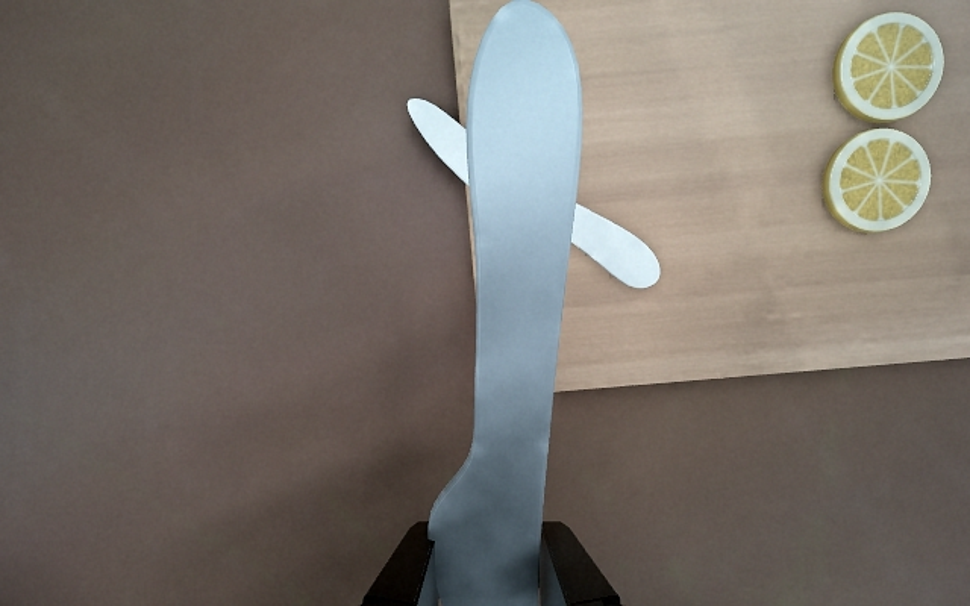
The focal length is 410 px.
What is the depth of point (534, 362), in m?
0.093
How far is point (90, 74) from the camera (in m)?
0.255
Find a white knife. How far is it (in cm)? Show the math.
Location: (593, 234)
Edge pixels: (600, 264), (625, 230)
Apparent size = √((625 − 600)² + (264 − 230)²) = 42 px
Real size ≈ 2.5 cm
Depth = focal length × real size / apparent size = 410 × 2.5 / 42 = 24.4 cm
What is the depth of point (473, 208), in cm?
9.0
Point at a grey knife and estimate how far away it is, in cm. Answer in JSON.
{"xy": [517, 223], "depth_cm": 9.0}
